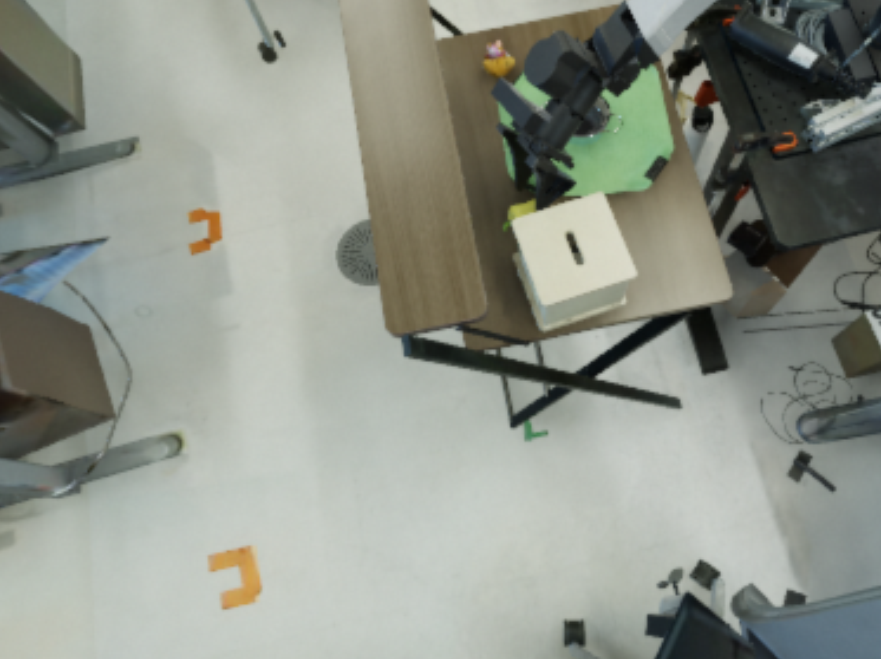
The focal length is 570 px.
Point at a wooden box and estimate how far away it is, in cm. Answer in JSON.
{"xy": [605, 282], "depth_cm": 83.4}
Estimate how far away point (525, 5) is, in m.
1.983
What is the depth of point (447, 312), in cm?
81.3
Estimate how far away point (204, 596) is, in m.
1.535
